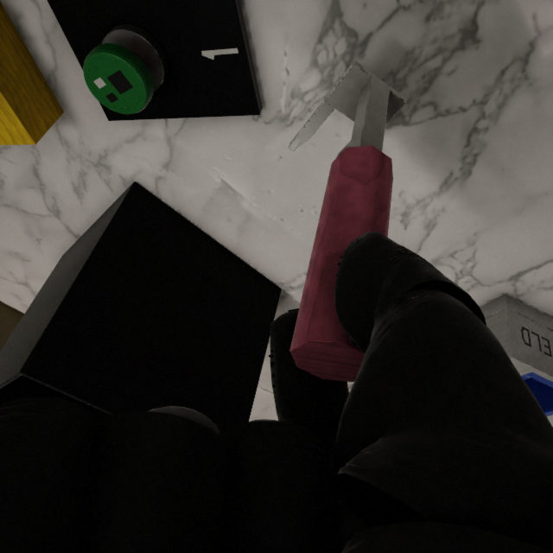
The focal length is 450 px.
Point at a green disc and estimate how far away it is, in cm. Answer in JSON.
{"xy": [125, 57], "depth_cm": 19.9}
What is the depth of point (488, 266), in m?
0.30
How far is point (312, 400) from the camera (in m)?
0.12
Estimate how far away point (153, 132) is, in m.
0.27
